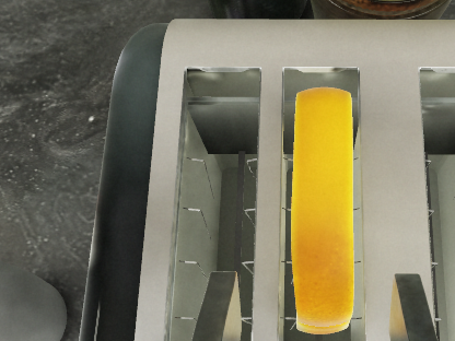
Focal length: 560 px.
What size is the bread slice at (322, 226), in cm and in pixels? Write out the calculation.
True size ≈ 9.5 cm
Endpoints: (321, 87), (323, 334)
Apparent size = sqrt((323 - 321)^2 + (334 - 87)^2) = 247 px
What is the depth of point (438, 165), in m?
0.401
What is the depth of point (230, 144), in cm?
33.5
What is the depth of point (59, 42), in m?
0.489
